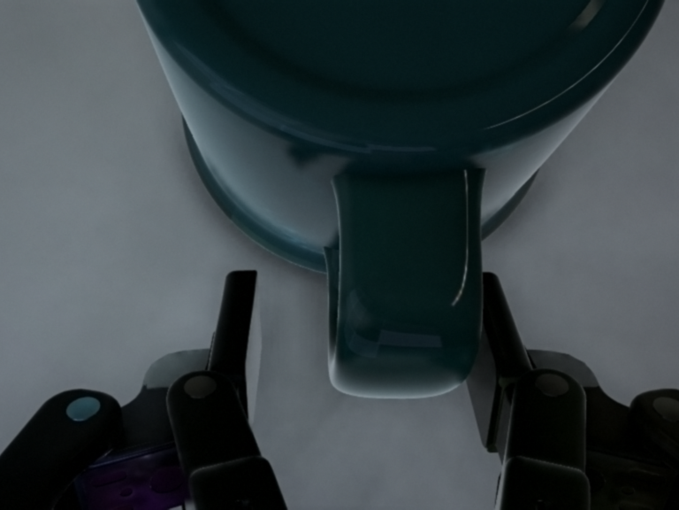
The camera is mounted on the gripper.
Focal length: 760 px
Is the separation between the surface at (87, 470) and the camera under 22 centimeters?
Yes.
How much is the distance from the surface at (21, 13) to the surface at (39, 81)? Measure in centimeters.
Close to 2.3 centimeters.
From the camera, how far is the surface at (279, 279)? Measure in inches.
Maybe 8.2 inches.
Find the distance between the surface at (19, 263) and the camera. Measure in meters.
The surface at (19, 263) sits about 0.208 meters away.
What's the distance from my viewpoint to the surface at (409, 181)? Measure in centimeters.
12.7 centimeters.
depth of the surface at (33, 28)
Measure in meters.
0.222 meters or so.
